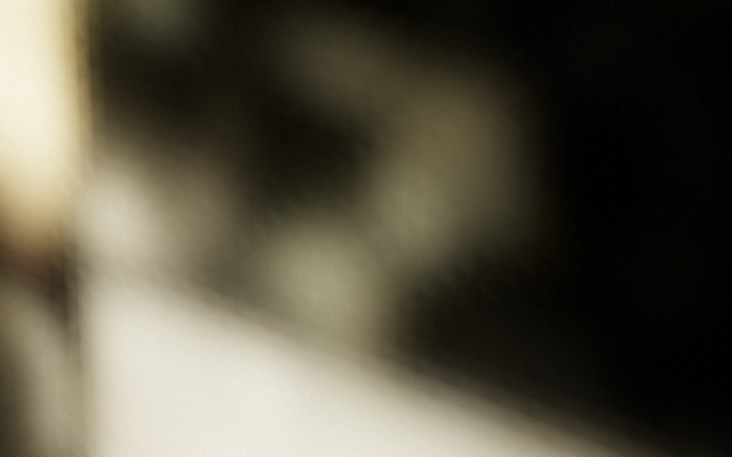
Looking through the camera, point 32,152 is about 2.06 m away.
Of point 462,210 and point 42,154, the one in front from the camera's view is point 462,210.
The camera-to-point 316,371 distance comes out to 1.82 m.
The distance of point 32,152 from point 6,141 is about 0.05 m.
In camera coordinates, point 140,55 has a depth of 1.87 m.
